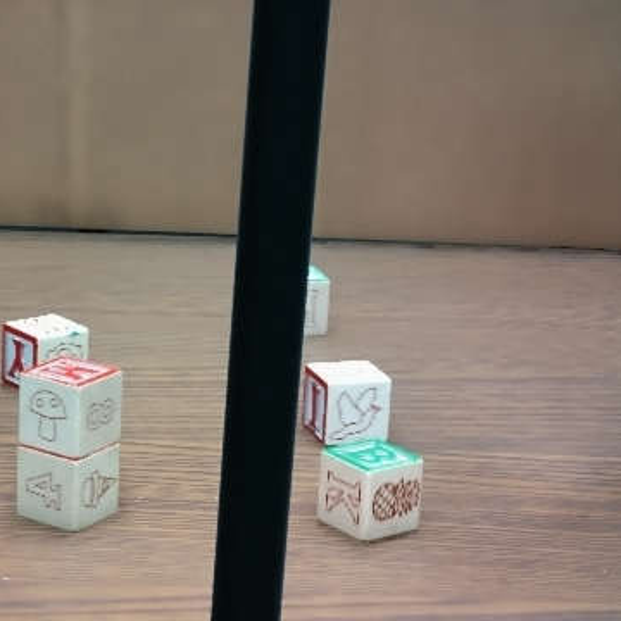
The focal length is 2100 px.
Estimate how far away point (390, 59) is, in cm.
126.0
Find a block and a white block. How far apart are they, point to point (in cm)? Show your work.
Block: pixel (376, 494), depth: about 82.1 cm
White block: pixel (356, 406), depth: about 93.0 cm
Difference in the image plane: about 3.0 cm
Depth difference = 93.0 - 82.1 = 10.9 cm
Straight-line distance = sqrt(difference in the image plane^2 + depth difference^2) = sqrt(3.0^2 + 10.9^2) = 11.3 cm
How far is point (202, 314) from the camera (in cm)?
113.3
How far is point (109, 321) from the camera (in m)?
1.115
